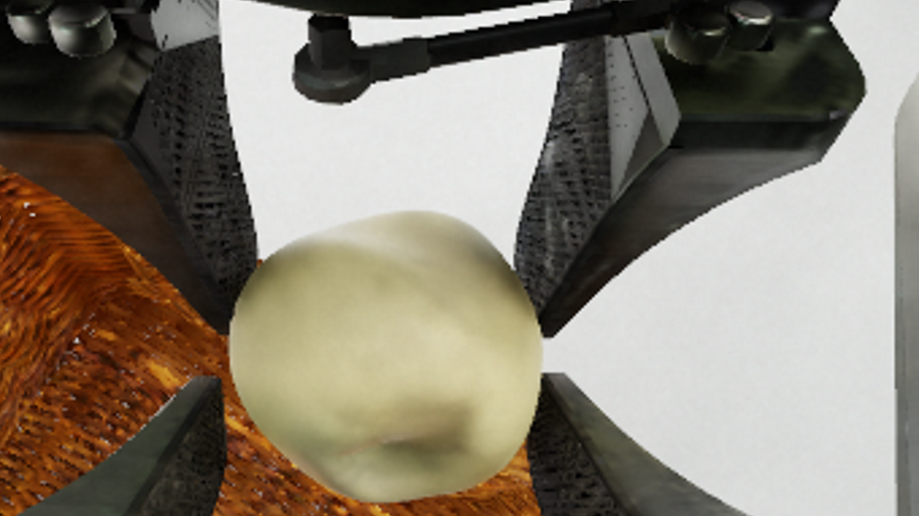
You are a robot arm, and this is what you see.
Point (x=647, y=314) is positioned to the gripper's right.
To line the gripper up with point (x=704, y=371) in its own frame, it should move 5.4 in right and 2.9 in down.
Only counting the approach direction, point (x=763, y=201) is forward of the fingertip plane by 6.4 in.
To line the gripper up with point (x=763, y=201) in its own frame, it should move 6.5 in right and 0.5 in down.
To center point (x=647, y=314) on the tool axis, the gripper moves 4.5 in right and 2.1 in down.
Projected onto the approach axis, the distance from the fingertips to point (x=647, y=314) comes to 5.3 in.
